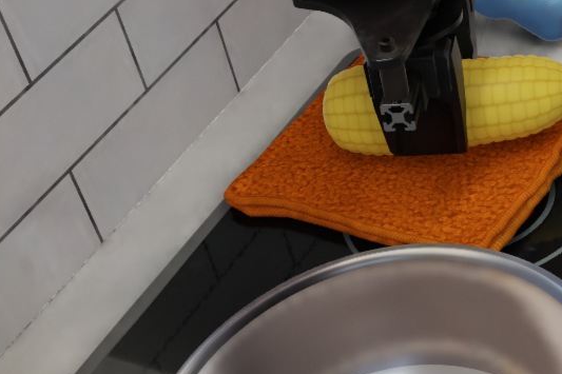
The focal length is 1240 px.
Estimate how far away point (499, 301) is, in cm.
34.3
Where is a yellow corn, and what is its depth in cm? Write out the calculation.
Location: (518, 105)
Edge pixels: (516, 54), (523, 136)
Size in pixels = √((523 − 516)² + (136 − 54)²) = 82 px
True size ≈ 2.8 cm
Distance = focal length × true size / size in pixels = 1240 × 2.8 / 82 = 42.3 cm
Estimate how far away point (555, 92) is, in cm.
41.4
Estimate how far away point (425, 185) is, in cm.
43.2
